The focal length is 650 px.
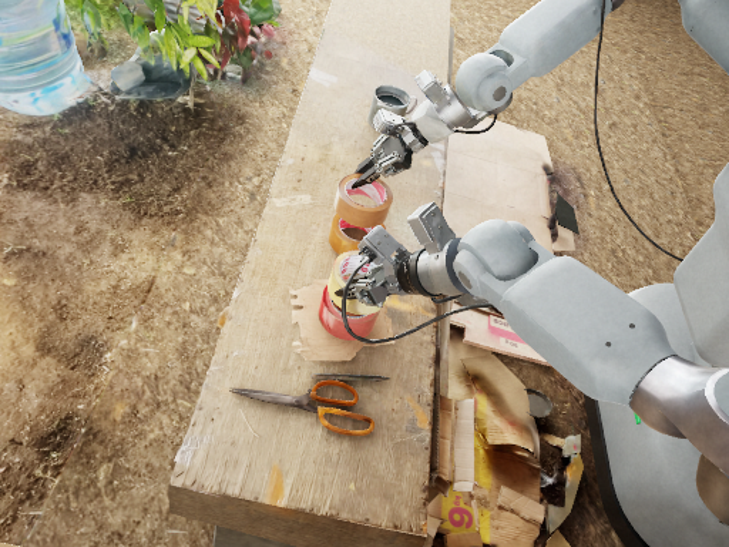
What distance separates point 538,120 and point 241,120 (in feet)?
3.36

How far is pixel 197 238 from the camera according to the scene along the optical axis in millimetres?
1537

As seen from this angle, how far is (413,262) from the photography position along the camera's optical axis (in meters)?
0.87

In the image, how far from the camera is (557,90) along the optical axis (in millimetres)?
2401

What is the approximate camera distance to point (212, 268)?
58.26 inches

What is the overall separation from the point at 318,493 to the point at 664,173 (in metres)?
1.78

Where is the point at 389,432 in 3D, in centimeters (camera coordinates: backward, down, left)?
(-100.2, 24.6, -3.9)

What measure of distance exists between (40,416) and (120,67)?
3.088ft

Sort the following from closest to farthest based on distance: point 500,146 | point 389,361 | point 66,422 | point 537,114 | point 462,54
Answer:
point 389,361 < point 66,422 < point 500,146 < point 537,114 < point 462,54

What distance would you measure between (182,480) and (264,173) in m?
1.02

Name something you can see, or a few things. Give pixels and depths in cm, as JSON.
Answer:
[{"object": "dark flat sheet", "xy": [561, 208], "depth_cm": 192.4}, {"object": "orange-handled scissors", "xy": [294, 400], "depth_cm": 99.4}, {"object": "orange-brown tape roll", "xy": [345, 204], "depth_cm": 117.1}]

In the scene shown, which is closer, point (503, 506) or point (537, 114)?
point (503, 506)

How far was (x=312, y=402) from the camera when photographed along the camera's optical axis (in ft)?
3.31

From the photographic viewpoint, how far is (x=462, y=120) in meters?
1.13

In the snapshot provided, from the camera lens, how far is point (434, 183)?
1437mm

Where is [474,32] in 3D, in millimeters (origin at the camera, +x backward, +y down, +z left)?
(-2574, -960, -439)

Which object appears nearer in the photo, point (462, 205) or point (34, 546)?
point (34, 546)

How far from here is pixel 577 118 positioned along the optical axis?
2295 millimetres
